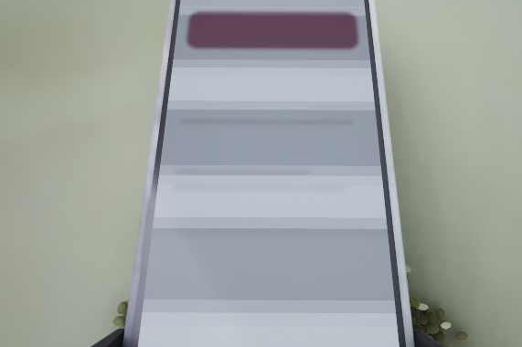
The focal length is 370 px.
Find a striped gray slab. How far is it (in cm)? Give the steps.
Position in the image: (266, 152)
Edges: (145, 175), (394, 175)
Apparent size = 394 - 145 = 249 px
Actual size ~ 7.5 cm
Distance = focal length * actual size / apparent size = 370 * 7.5 / 249 = 11.1 cm
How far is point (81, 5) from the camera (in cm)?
22.5
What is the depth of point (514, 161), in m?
0.187
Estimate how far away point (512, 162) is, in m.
0.187
